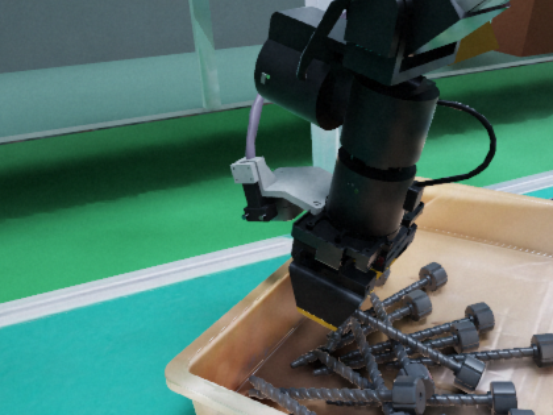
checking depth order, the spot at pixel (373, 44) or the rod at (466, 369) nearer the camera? spot at pixel (373, 44)
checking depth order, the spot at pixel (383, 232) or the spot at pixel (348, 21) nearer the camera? spot at pixel (348, 21)
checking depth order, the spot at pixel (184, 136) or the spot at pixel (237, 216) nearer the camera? spot at pixel (237, 216)
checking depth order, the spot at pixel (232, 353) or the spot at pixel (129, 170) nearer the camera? spot at pixel (232, 353)
